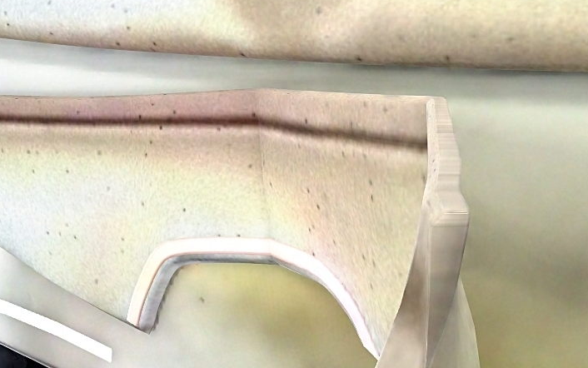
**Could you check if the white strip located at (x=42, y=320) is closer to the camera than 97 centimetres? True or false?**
true

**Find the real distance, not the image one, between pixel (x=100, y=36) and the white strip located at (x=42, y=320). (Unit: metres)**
0.215

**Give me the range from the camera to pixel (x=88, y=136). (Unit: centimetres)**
45.0

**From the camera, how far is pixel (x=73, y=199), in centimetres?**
47.0

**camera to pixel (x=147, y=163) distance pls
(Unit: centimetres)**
42.7

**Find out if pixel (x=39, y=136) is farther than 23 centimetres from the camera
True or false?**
true

